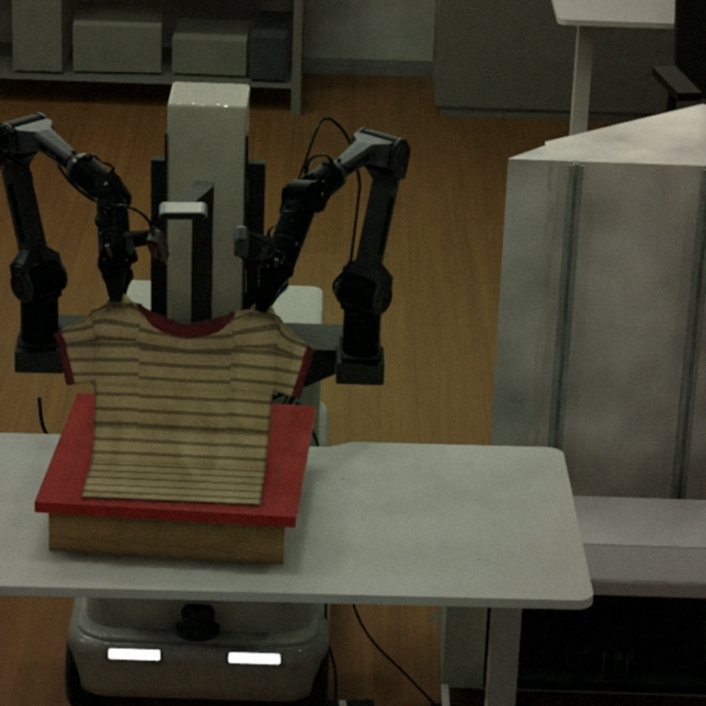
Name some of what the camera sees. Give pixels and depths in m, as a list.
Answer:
- board [192,522]: 4.270 m

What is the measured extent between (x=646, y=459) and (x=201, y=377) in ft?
4.682

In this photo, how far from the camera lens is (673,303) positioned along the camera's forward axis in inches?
211.10

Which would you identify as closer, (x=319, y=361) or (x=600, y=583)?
(x=319, y=361)

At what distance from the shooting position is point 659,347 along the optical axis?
212.65 inches

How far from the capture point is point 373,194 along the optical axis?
471.0 cm

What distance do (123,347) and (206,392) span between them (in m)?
0.164

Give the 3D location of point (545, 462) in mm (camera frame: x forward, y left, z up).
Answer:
(4701, -360, -205)

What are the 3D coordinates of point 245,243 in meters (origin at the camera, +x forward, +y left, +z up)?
(4.402, 0.187, 0.192)

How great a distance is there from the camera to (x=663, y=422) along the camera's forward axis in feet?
17.949

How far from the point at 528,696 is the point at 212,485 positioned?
132.4 centimetres

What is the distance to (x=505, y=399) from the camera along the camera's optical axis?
17.882 ft

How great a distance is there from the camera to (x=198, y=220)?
4.775 m

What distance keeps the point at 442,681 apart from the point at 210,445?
110.4 centimetres

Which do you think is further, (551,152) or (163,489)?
(551,152)

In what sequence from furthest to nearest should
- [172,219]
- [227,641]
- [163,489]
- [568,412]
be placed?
1. [568,412]
2. [227,641]
3. [172,219]
4. [163,489]

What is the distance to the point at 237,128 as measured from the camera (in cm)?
482.6

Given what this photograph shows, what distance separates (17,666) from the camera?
541.4 cm
